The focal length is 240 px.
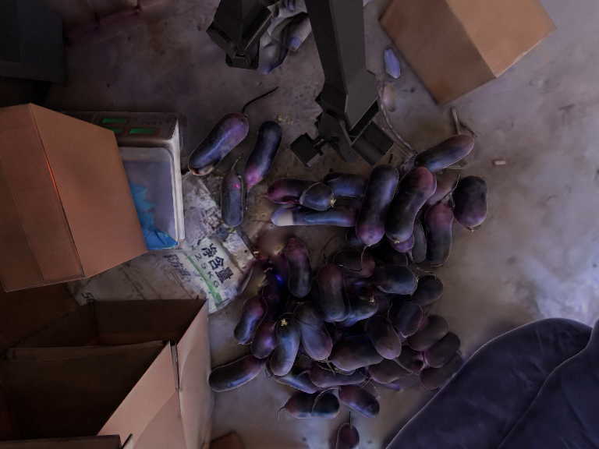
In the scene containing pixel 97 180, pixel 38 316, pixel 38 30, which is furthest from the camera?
pixel 38 316

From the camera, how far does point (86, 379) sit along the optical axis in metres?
0.468

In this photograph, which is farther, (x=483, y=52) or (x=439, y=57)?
(x=439, y=57)

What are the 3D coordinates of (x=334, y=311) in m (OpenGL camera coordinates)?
(0.084, -0.207, -0.578)

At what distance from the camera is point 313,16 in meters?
0.221

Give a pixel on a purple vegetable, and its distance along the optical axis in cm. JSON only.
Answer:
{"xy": [370, 223], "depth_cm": 56.2}

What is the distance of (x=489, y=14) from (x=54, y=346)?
1115mm

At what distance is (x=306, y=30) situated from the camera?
55.4 cm

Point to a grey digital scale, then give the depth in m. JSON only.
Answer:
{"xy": [159, 180], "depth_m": 0.529}

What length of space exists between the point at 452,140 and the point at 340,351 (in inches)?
23.05

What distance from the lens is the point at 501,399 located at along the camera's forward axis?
58.1 centimetres

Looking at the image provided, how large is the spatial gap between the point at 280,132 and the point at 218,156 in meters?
0.157

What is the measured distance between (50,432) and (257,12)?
85.2cm

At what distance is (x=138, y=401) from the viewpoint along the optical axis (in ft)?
1.242

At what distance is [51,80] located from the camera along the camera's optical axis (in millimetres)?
564

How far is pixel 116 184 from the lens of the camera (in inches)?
19.29

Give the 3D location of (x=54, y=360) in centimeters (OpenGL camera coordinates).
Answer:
(-45.7, -25.4, -45.4)

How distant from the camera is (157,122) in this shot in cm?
55.7

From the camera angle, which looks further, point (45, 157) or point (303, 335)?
point (303, 335)
